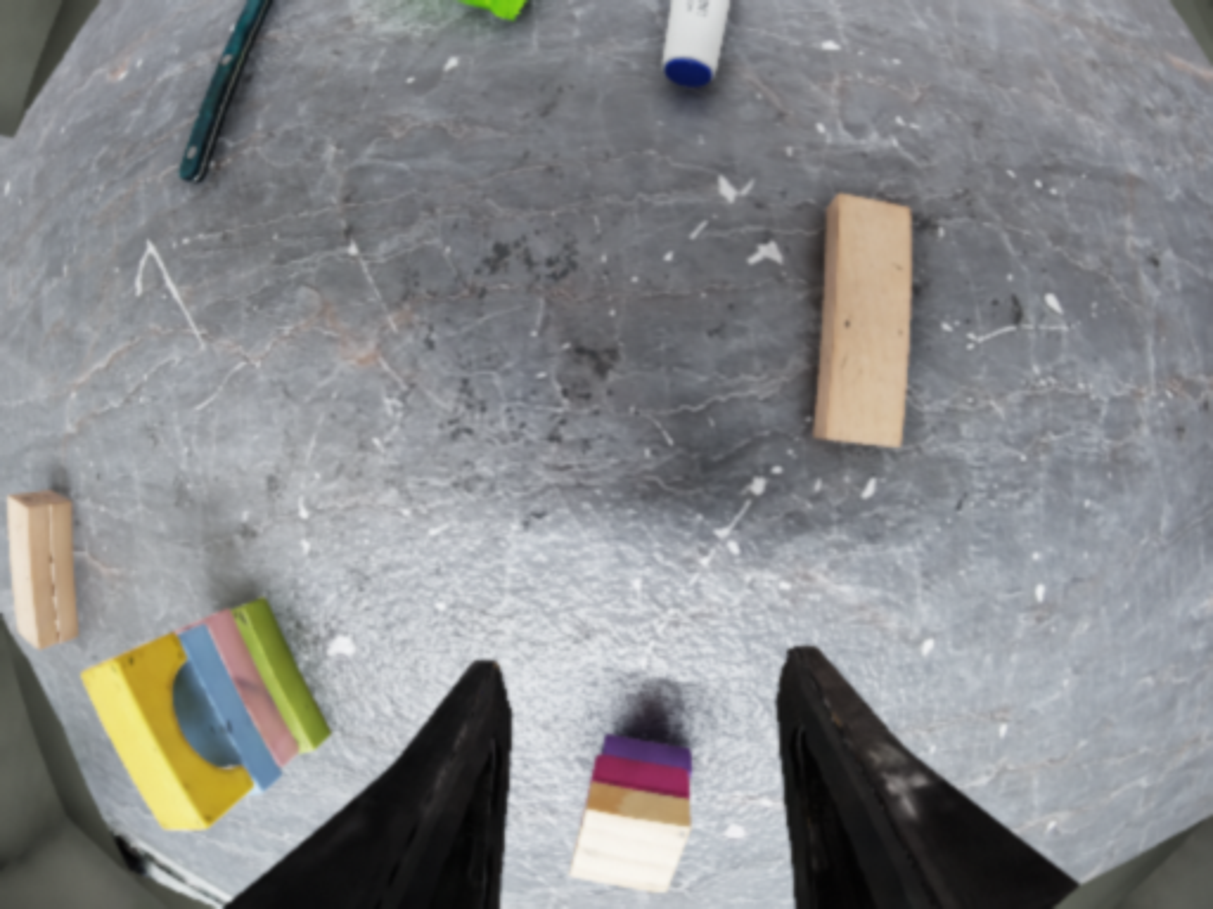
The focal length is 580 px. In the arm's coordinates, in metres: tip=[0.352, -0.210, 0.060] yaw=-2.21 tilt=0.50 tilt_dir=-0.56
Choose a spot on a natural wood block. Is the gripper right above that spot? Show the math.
Natural wood block: pixel (854, 403)
Where the gripper would land: (649, 576)
Offset right in the picture ≈ 0.061 m
Offset up in the picture ≈ 0.052 m
Picture right, in the arm's axes = (cos(yaw), sin(yaw)) = (cos(-2.21), sin(-2.21)) = (-0.597, -0.803)
Picture up, in the arm's axes = (-sin(yaw), cos(yaw)) = (0.803, -0.597)
Move = offset right * picture right + offset up * picture up = 0.061 * (-0.597, -0.803) + 0.052 * (0.803, -0.597) = (0.005, -0.080) m
Target = tip + move = (0.352, -0.210) + (0.005, -0.080) = (0.357, -0.290) m
Length of the move = sqrt(0.005^2 + (-0.080)^2) = 0.080 m
Lined up (within 0.02 m)? 0.080 >= 0.02, so no
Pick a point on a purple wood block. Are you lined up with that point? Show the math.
Purple wood block: pixel (650, 751)
Where the gripper would land: (649, 576)
Offset right in the picture ≈ 0.000 m
Offset up in the picture ≈ -0.060 m
Picture right, in the arm's axes = (cos(yaw), sin(yaw)) = (cos(-2.21), sin(-2.21)) = (-0.597, -0.803)
Picture up, in the arm's axes = (-sin(yaw), cos(yaw)) = (0.803, -0.597)
Move = offset right * picture right + offset up * picture up = 0.000 * (-0.597, -0.803) + (-0.060) * (0.803, -0.597) = (-0.048, 0.036) m
Target = tip + move = (0.352, -0.210) + (-0.048, 0.036) = (0.304, -0.174) m
Length of the move = sqrt((-0.048)^2 + 0.036^2) = 0.060 m
Lined up (within 0.02 m)? 0.060 >= 0.02, so no
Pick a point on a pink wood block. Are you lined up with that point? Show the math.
Pink wood block: pixel (257, 697)
Where the gripper would land: (649, 576)
Offset right in the picture ≈ -0.139 m
Offset up in the picture ≈ -0.044 m
Picture right, in the arm's axes = (cos(yaw), sin(yaw)) = (cos(-2.21), sin(-2.21)) = (-0.597, -0.803)
Picture up, in the arm's axes = (-sin(yaw), cos(yaw)) = (0.803, -0.597)
Move = offset right * picture right + offset up * picture up = -0.139 * (-0.597, -0.803) + (-0.044) * (0.803, -0.597) = (0.048, 0.138) m
Target = tip + move = (0.352, -0.210) + (0.048, 0.138) = (0.400, -0.072) m
Length of the move = sqrt(0.048^2 + 0.138^2) = 0.146 m
Lined up (within 0.02 m)? 0.146 >= 0.02, so no
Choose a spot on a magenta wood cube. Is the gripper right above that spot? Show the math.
Magenta wood cube: pixel (678, 777)
Where the gripper would land: (649, 576)
Offset right in the picture ≈ 0.008 m
Offset up in the picture ≈ -0.061 m
Picture right, in the arm's axes = (cos(yaw), sin(yaw)) = (cos(-2.21), sin(-2.21)) = (-0.597, -0.803)
Picture up, in the arm's axes = (-sin(yaw), cos(yaw)) = (0.803, -0.597)
Move = offset right * picture right + offset up * picture up = 0.008 * (-0.597, -0.803) + (-0.061) * (0.803, -0.597) = (-0.054, 0.030) m
Target = tip + move = (0.352, -0.210) + (-0.054, 0.030) = (0.298, -0.180) m
Length of the move = sqrt((-0.054)^2 + 0.030^2) = 0.062 m
Lined up (within 0.02 m)? 0.062 >= 0.02, so no
